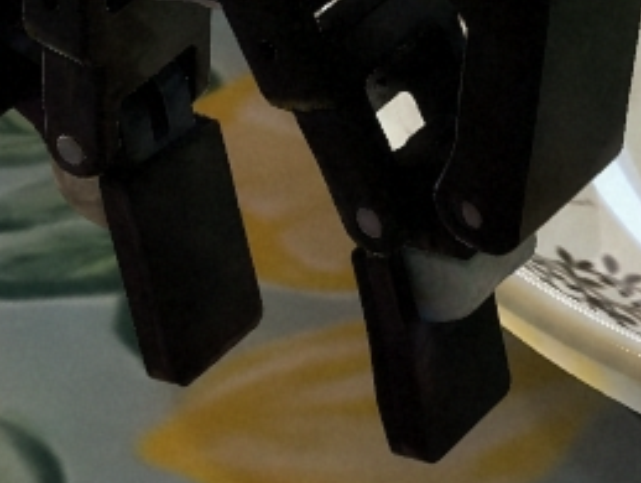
Relative to the camera, pixel <508, 340> sits at a depth of 83 cm.
As for pixel <404, 229> and pixel <308, 449>, the farther away is pixel <308, 449>.
From the viewpoint of this photo, pixel <231, 144> is 89 cm away.
The camera is separated from pixel <464, 241> by 56 cm.
The z-distance from the camera to pixel <181, 226> is 62 cm.
